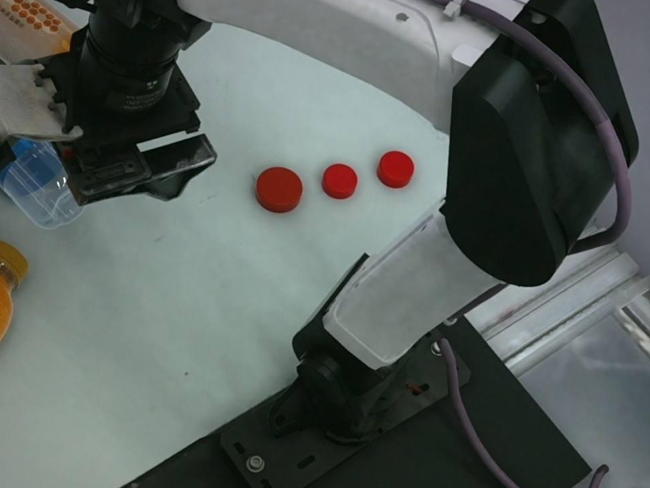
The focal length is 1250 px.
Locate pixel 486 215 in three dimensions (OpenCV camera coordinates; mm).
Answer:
(79, -14, 610)

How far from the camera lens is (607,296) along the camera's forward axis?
42.25 inches

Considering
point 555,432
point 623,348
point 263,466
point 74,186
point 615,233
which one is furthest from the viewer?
point 623,348

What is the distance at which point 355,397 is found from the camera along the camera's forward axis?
859 mm

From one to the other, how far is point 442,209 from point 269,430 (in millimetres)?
338

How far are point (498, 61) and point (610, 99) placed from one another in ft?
0.270

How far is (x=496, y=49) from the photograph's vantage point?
1.925ft

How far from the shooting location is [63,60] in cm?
81.0

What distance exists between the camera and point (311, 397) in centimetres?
93.9

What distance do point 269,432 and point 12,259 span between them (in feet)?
0.769

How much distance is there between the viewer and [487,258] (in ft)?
2.080

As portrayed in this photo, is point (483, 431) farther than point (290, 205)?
No

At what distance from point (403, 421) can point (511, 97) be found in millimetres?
444

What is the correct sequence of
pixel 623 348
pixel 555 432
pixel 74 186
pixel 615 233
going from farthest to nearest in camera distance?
pixel 623 348
pixel 555 432
pixel 74 186
pixel 615 233

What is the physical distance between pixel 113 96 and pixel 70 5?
71mm

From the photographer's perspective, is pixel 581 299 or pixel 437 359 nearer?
pixel 437 359

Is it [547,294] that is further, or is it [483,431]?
[547,294]

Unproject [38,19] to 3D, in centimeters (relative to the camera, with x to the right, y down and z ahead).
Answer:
(-23.9, -18.7, 104.2)

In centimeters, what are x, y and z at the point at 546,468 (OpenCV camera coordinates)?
(17.1, 17.2, 96.0)

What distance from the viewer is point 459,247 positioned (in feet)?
2.107

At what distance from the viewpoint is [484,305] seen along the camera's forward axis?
1.048 meters

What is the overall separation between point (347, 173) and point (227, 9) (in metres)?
0.436

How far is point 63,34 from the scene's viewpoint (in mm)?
1037
